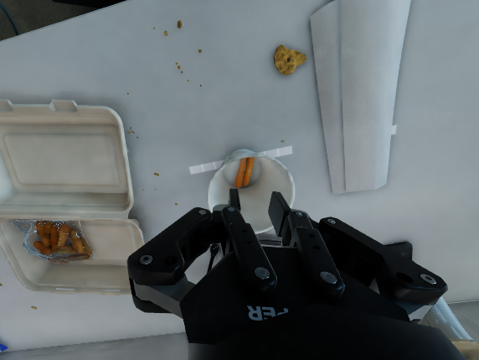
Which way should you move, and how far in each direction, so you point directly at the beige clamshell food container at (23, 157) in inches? 12.9 inches left, 0.1 inches up
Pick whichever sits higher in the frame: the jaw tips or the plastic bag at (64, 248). the jaw tips
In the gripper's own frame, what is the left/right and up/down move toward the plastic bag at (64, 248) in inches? 11.4 inches left, 5.6 inches down
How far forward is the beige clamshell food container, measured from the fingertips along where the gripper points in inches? 5.4 inches
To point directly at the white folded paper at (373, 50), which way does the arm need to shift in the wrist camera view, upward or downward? up
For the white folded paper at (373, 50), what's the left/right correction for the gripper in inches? 5.7 inches right
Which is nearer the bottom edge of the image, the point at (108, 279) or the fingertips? the point at (108, 279)
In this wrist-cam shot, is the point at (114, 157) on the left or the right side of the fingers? left
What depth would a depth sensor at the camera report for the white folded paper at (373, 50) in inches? 9.0 inches
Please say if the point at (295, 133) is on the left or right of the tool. right
